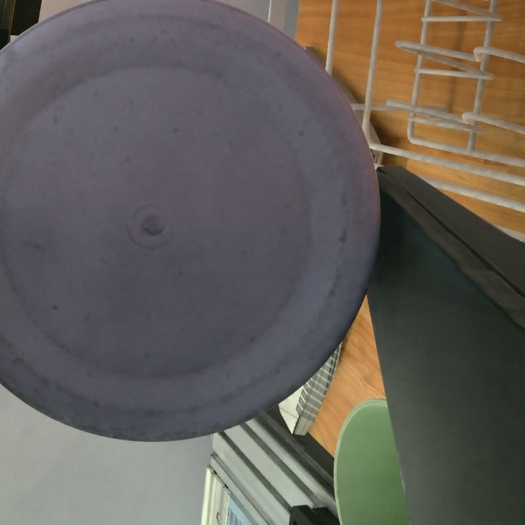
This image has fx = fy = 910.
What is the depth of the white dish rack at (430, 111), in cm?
46.3
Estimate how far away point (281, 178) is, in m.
0.120
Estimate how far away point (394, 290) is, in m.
0.130
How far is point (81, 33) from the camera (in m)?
0.116
